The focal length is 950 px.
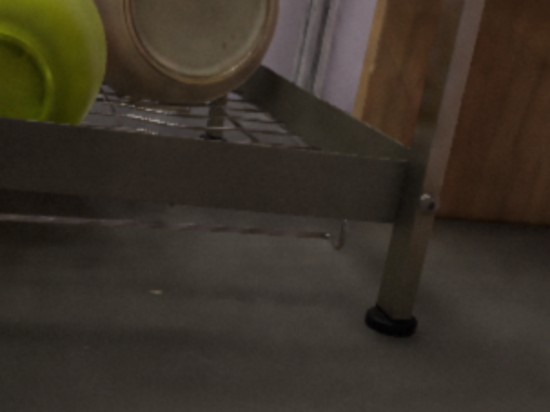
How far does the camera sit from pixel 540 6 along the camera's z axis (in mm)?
669

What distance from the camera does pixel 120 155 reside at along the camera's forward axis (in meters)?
0.404

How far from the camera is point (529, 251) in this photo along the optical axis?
2.141 ft

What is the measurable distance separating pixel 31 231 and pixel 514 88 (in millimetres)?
355

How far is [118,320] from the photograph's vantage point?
1.331 feet

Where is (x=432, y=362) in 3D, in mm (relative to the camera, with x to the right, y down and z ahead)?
(70, 70, 429)

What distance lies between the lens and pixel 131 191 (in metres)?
0.411

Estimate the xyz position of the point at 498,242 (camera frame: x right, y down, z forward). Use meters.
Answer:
(0.149, 0.025, 0.661)

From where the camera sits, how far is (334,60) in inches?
46.07

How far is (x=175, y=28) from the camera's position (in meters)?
0.633

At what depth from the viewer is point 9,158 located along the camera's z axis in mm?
391

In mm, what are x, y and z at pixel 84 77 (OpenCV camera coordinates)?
(-90, -61, 448)

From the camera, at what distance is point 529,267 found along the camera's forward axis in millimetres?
613
